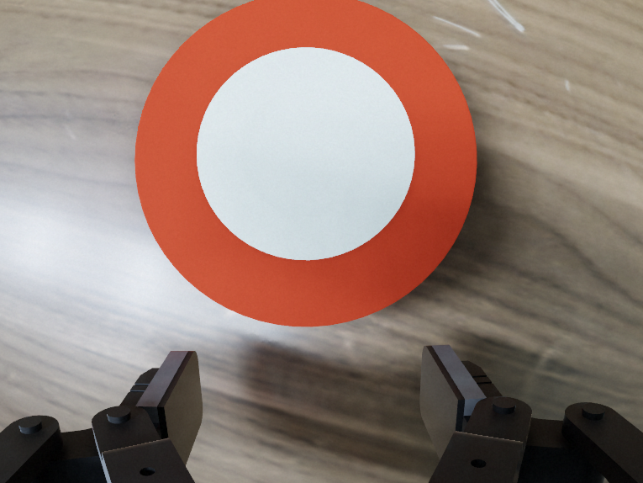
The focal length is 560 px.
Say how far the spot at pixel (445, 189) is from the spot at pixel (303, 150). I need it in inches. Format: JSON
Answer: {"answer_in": 1.5}
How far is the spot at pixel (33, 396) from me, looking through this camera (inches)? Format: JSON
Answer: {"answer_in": 7.1}
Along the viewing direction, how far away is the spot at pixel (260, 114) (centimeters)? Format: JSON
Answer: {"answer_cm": 14.1}
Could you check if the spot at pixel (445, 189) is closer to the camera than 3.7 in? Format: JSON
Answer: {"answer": false}
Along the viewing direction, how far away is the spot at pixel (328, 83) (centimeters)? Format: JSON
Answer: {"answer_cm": 14.1}
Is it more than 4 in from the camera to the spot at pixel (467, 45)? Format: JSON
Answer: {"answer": true}
